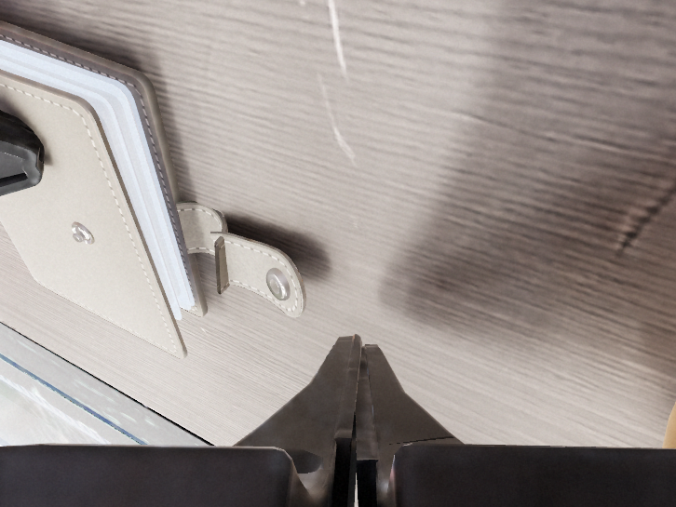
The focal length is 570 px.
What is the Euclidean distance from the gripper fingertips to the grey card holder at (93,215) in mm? About 83mm
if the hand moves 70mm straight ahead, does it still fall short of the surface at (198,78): No
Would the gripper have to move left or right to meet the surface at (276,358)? Left
